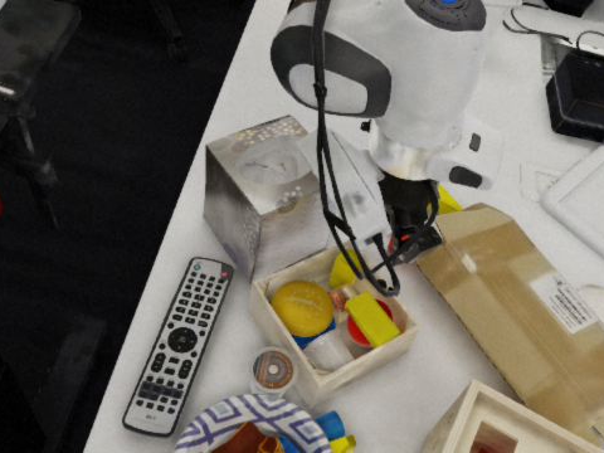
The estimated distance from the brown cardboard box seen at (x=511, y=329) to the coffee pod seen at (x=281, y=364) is 258 millimetres.
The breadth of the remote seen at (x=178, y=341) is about 51 millimetres.
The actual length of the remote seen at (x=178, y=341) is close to 205 millimetres.
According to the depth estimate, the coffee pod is 641 millimetres from the camera.
